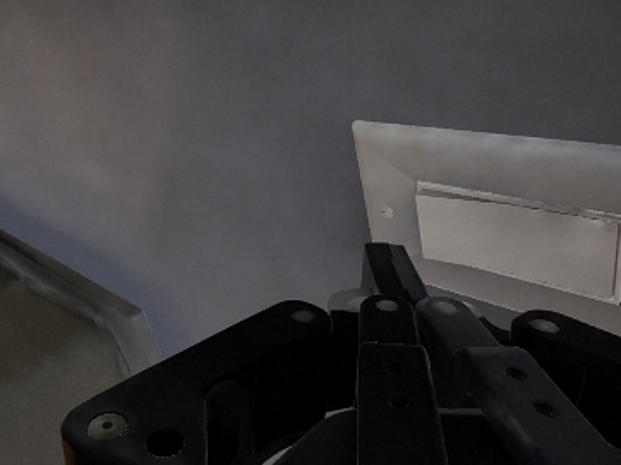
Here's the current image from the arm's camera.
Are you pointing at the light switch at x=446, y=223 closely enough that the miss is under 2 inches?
Yep.

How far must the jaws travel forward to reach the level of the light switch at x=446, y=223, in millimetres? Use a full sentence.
Only counting the approach direction, the light switch at x=446, y=223 is forward of the fingertip plane by 38 millimetres.

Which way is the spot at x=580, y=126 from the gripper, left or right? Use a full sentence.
Horizontally, the spot at x=580, y=126 is offset from the gripper to the right.

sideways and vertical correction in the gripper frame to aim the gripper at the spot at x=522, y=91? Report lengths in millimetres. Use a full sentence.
The in-plane displacement from the gripper axis to the spot at x=522, y=91 amounts to 41 millimetres to the right and 52 millimetres up.

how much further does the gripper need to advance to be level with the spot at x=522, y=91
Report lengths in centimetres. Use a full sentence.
Measured along the approach axis, the fingertips are short of the spot at x=522, y=91 by 2.0 centimetres.

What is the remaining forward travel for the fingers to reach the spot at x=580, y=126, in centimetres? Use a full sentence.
The along-axis distance from the fingertips to the spot at x=580, y=126 works out to 1.2 centimetres.

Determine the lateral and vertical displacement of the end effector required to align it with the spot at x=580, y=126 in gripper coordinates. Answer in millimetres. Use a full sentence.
The alignment correction needed for the spot at x=580, y=126 in the gripper's own frame is 55 millimetres to the right and 43 millimetres up.

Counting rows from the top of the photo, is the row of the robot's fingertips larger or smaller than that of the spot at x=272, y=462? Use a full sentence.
The row number is smaller for the robot's fingertips.

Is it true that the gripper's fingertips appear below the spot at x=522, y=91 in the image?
Yep.

